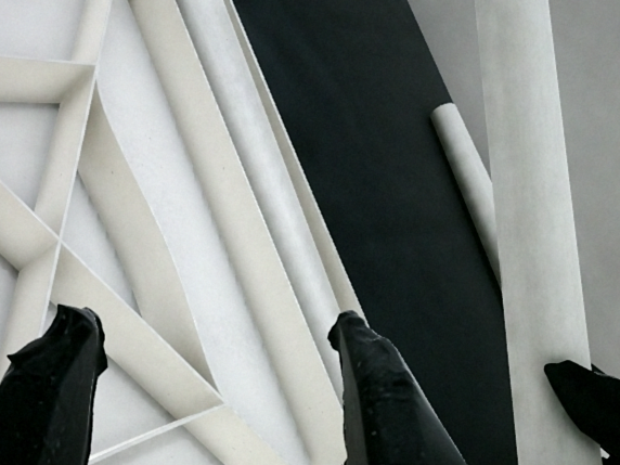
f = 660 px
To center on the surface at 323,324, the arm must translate right.
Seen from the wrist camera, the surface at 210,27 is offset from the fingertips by 2.8cm left.
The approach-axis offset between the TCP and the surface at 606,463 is 10.3cm.
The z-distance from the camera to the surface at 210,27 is 40.8cm.
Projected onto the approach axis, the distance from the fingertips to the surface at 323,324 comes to 17.1cm.
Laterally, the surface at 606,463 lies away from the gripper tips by 19.2cm right.
